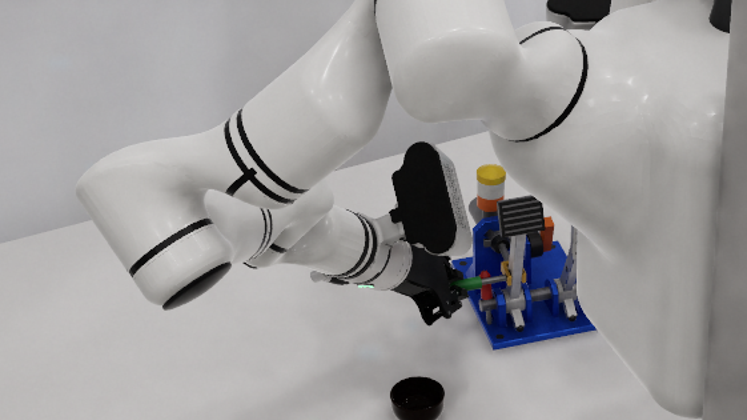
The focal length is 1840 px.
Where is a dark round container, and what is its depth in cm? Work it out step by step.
Pixel: (416, 402)
Edge pixels: (390, 401), (444, 401)
Span in the image = 444 - 390 = 54 px
Real span ≈ 5.0 cm
Distance from the camera = focal length × real span / span in the image = 1840 × 5.0 / 54 = 170.4 cm
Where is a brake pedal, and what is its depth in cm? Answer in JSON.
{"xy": [511, 224], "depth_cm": 170.4}
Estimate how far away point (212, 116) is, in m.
1.979
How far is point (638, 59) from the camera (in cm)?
122.0
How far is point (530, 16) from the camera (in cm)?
207.9
